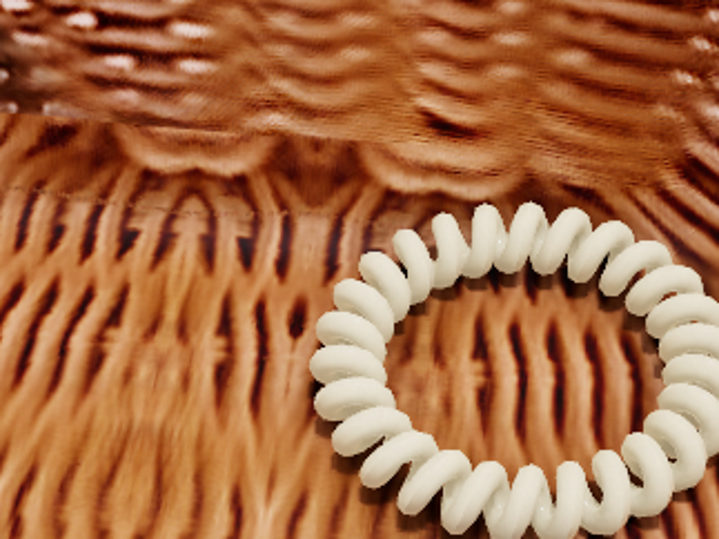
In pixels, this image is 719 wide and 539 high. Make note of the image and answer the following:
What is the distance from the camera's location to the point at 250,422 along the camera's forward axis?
0.742ft

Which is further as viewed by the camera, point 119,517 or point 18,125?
point 18,125

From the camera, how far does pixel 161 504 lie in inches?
8.56

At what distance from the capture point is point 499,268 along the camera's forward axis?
0.791ft

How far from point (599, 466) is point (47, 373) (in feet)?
0.251

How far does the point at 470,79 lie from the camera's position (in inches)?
9.39

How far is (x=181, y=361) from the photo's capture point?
23.2 cm

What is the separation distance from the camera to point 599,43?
9.29 inches

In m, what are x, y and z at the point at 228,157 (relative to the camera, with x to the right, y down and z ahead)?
(-0.019, -0.016, 0.246)

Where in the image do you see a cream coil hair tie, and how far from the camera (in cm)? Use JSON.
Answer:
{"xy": [346, 344], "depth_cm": 23.1}

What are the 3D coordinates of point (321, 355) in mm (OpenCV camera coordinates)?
(-5, 11, 222)

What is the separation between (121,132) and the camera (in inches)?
9.70

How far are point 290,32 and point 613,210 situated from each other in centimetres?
5.4

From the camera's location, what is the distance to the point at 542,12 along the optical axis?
234 millimetres

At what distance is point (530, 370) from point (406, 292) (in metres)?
0.020

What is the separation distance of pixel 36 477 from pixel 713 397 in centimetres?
8.9
